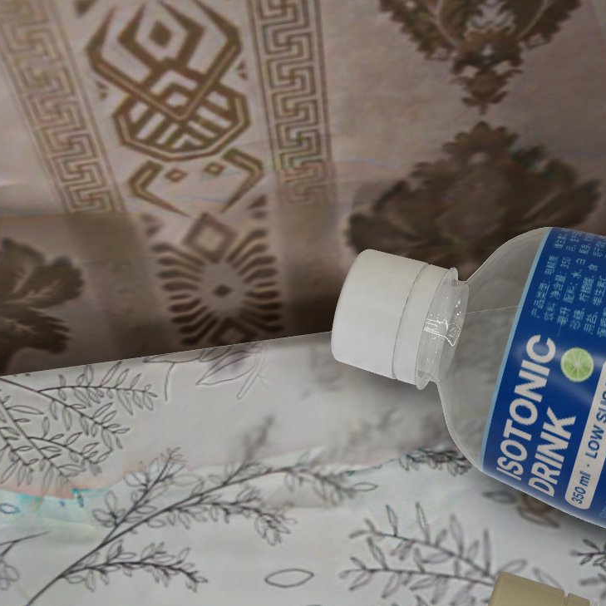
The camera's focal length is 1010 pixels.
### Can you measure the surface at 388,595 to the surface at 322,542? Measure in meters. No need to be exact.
0.02 m

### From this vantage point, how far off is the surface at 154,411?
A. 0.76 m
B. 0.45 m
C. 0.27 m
C

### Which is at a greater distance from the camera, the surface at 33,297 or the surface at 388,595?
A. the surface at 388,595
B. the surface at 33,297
B

